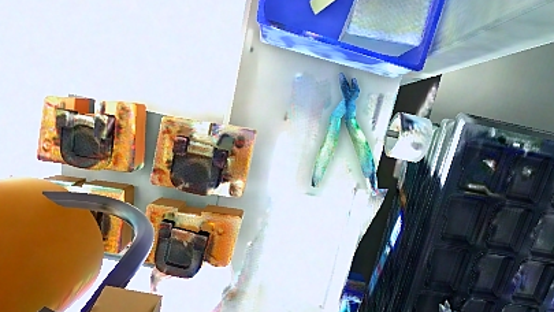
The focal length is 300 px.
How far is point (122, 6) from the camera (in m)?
0.309
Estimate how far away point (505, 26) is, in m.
0.181
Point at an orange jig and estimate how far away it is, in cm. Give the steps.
Location: (182, 225)
Opposite edges: (185, 278), (195, 208)
Span in the image = sqrt((195 - 185)^2 + (278 - 208)^2) = 71 px
Real span: about 6.7 cm
Depth = focal length * real span / span in the image = 300 * 6.7 / 71 = 28.3 cm
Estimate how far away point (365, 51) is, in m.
0.261
